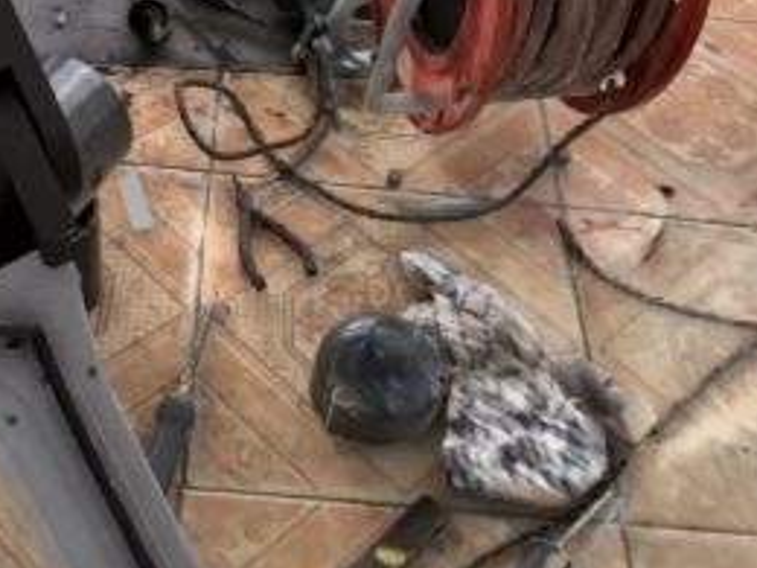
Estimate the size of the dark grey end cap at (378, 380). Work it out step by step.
True span ≈ 9.0 cm
Edges: (363, 442), (394, 314)
Span in pixels = sqrt((394 - 363)^2 + (442 - 314)^2) = 132 px
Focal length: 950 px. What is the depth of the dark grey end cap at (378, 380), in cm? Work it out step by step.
Depth = focal length * true span / span in pixels = 950 * 9.0 / 132 = 64.8 cm
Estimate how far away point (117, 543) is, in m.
0.353
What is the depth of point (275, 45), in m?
0.898
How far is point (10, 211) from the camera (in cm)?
32.0
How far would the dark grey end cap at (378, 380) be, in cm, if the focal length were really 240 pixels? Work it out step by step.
Depth = focal length * true span / span in pixels = 240 * 9.0 / 132 = 16.4 cm
